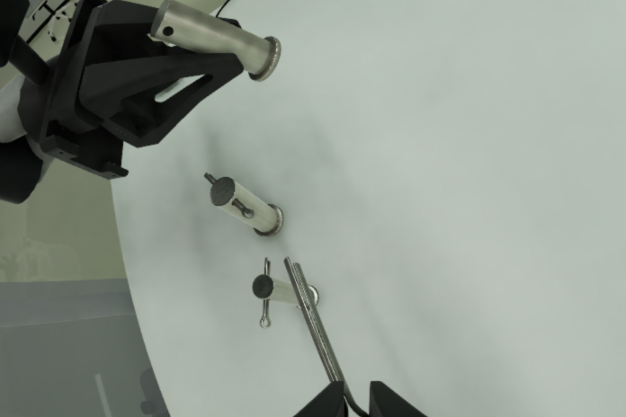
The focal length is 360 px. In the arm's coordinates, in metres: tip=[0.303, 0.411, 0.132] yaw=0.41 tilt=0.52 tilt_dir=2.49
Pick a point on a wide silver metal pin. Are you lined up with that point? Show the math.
Wide silver metal pin: pixel (173, 25)
Going straight down, the gripper lands at: (412, 358)
Offset right in the picture: about -0.077 m
Offset up in the picture: about 0.136 m
Picture right, in the arm's axes = (cos(yaw), sin(yaw)) = (cos(0.41), sin(0.41)) = (0.917, 0.399)
Picture up, in the arm's axes = (-sin(yaw), cos(yaw)) = (-0.399, 0.917)
Move = offset right * picture right + offset up * picture up = -0.077 * (0.917, 0.399) + 0.136 * (-0.399, 0.917) = (-0.125, 0.094) m
Target = tip + move = (0.303, 0.411) + (-0.125, 0.094) = (0.178, 0.505) m
Distance to move = sqrt((-0.125)^2 + 0.094^2) = 0.156 m
Lined up (within 0.02 m)? 0.156 >= 0.02, so no
